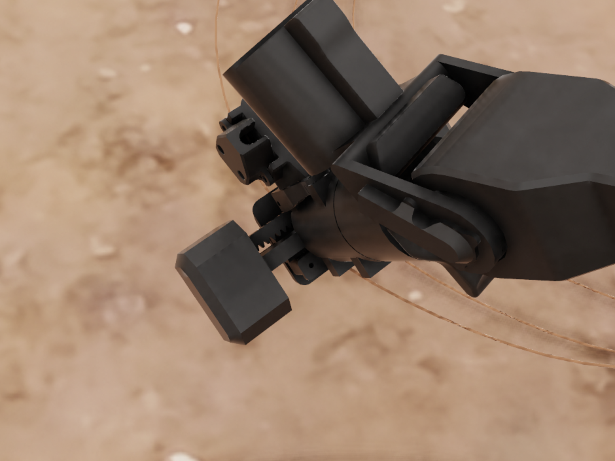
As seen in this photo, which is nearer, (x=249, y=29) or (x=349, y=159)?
(x=349, y=159)

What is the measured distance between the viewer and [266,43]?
1.016 feet

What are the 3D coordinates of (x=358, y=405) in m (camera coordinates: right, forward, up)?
(0.036, 0.533, -0.122)

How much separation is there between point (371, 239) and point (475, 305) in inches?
9.64

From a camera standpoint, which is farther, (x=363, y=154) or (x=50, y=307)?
(x=50, y=307)

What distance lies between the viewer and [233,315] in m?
0.41

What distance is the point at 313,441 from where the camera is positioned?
52.2 centimetres

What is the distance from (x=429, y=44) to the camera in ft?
2.27

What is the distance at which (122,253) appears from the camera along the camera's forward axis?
0.57 metres

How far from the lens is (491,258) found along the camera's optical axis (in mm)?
274

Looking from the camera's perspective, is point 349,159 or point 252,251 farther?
point 252,251

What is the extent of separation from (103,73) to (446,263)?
0.44 m

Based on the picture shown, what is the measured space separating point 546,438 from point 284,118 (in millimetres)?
329

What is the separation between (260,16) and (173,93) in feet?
0.40

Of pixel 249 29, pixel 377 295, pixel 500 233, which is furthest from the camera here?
pixel 249 29

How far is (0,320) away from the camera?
0.56 metres

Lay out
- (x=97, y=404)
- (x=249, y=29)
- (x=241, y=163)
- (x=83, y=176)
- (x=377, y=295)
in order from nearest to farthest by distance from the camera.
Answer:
1. (x=241, y=163)
2. (x=97, y=404)
3. (x=377, y=295)
4. (x=83, y=176)
5. (x=249, y=29)

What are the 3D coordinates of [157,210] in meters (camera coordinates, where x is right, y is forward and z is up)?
(-0.117, 0.595, 0.016)

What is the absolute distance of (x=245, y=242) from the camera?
1.363ft

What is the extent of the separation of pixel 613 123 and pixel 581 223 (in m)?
0.04

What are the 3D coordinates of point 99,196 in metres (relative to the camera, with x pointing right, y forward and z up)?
(-0.165, 0.602, 0.027)

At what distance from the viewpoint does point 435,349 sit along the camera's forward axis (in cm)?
54.9
